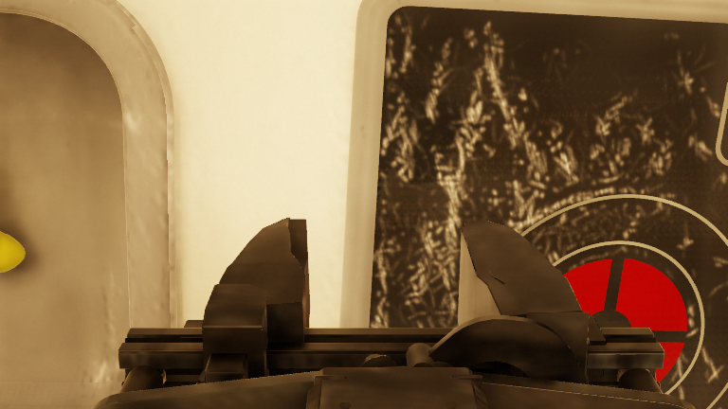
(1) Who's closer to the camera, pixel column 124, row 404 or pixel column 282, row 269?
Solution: Looks like pixel column 124, row 404.
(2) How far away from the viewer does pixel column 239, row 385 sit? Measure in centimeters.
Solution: Looks like 14.2 centimeters.
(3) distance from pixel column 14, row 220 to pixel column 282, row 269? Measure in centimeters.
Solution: Estimated: 18.8 centimeters.
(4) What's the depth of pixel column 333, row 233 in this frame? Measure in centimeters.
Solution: Close to 25.6 centimeters.
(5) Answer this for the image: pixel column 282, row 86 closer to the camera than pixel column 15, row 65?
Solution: yep
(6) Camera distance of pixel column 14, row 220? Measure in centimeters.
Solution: Roughly 32.0 centimeters.
